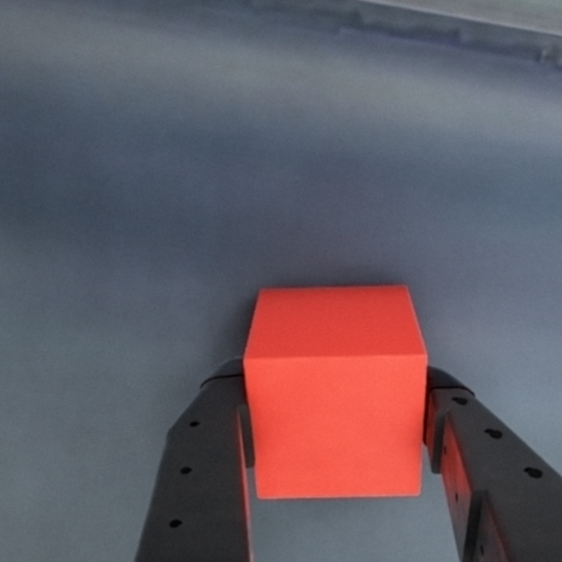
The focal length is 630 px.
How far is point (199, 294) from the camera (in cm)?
12.8
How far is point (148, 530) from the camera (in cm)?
8.0
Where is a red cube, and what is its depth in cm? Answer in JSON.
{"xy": [312, 402], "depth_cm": 10.5}
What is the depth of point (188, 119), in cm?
10.9
